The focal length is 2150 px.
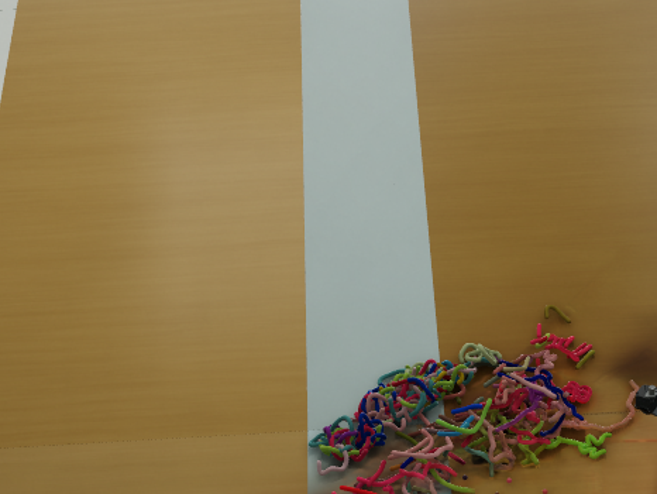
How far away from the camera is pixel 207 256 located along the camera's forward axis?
3329mm

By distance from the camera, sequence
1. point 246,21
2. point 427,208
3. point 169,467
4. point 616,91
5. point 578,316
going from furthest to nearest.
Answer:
point 246,21
point 616,91
point 427,208
point 578,316
point 169,467

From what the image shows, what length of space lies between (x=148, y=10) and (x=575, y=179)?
0.92 m

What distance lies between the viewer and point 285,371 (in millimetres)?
3108

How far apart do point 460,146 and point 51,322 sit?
74.8cm

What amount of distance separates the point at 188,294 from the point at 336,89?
0.57 m

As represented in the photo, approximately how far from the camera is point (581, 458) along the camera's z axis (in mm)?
2932

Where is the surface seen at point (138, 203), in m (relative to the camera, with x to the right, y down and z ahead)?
(-0.303, -0.069, 3.445)

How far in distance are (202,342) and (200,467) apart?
26.5cm

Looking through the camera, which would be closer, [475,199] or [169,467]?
[169,467]

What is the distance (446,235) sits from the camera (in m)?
3.34

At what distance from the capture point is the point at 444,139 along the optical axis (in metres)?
3.54

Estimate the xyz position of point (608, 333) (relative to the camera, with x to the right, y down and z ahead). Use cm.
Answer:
(40.9, 12.7, 313.1)

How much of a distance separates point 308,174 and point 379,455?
2.188ft

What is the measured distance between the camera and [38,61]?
3.79 m

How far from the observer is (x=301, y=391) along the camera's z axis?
307.3 centimetres

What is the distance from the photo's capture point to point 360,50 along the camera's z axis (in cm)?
375.6

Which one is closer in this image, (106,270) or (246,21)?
(106,270)

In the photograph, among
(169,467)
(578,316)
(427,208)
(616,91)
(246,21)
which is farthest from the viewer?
(246,21)

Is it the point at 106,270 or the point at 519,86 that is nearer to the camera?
the point at 106,270

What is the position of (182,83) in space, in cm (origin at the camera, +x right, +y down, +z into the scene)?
(-25.0, -27.9, 370.6)

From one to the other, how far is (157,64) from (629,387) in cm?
114.5

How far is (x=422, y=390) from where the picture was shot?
3.04 metres
